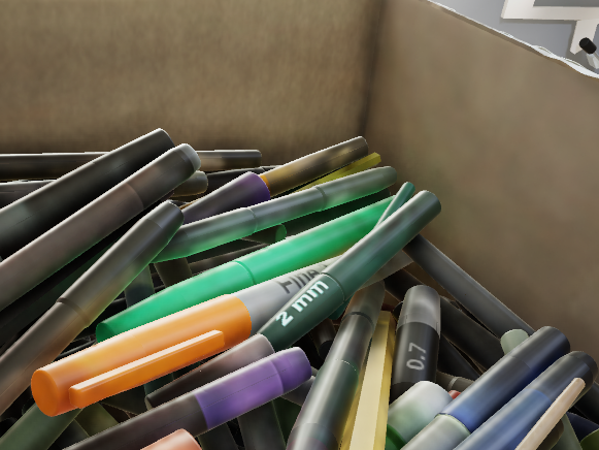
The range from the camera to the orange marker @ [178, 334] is 6.1 in.
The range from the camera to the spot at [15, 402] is 7.2 in.
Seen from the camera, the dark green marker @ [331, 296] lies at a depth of 7.0 in.
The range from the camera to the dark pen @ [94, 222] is 6.7 in.
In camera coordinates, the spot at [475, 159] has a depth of 8.7 in.
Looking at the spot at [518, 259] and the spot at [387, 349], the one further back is the spot at [518, 259].
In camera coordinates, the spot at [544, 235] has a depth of 8.1 in.
